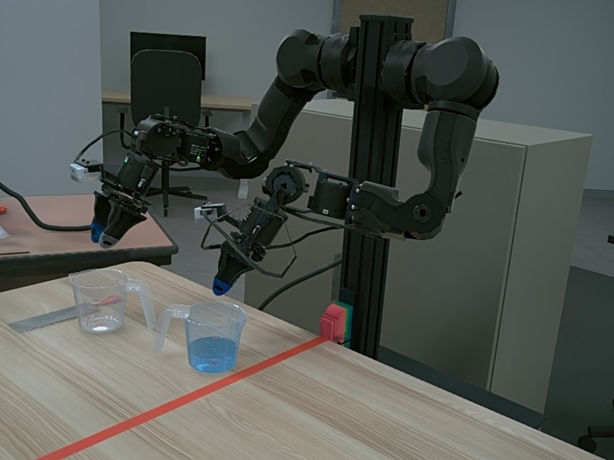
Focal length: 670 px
Need depth of the flat grey metal utensil near (62,315) from the camera. Answer in m. Number only.
1.18
Judging from the image, how far is the flat grey metal utensil near (62,315) from point (430,417) in m? Number only.
0.66
Which is nearer in depth, point (562,228) or the clear measuring cup near (216,348)?
clear measuring cup near (216,348)
